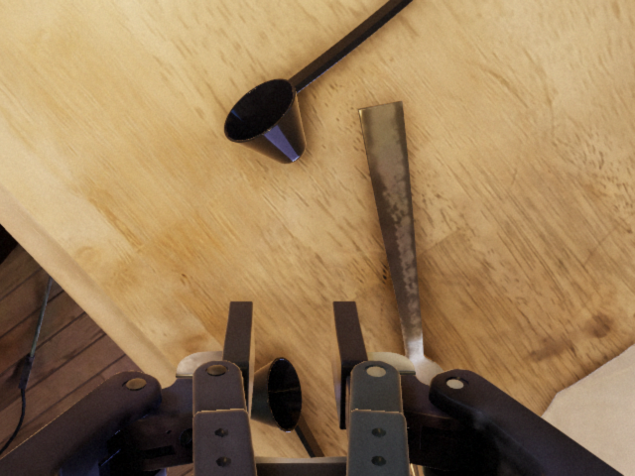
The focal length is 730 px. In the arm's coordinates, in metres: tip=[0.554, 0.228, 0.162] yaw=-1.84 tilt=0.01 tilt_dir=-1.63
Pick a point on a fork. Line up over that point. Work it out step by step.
Fork: at (388, 188)
Going straight down, the gripper lands at: (284, 201)
Offset right in the picture ~ 0.047 m
Offset up in the picture ~ 0.008 m
Picture right, in the arm's axes = (cos(yaw), sin(yaw)) = (cos(-1.84), sin(-1.84)) = (-0.266, -0.964)
Picture up, in the arm's axes = (-sin(yaw), cos(yaw)) = (0.964, -0.266)
Move = offset right * picture right + offset up * picture up = 0.047 * (-0.266, -0.964) + 0.008 * (0.964, -0.266) = (-0.005, -0.047) m
Target = tip + move = (0.554, 0.228) + (-0.005, -0.047) = (0.549, 0.181) m
Distance to move = sqrt((-0.005)**2 + (-0.047)**2) = 0.047 m
Already lined up (within 0.02 m)? 0.047 >= 0.02, so no
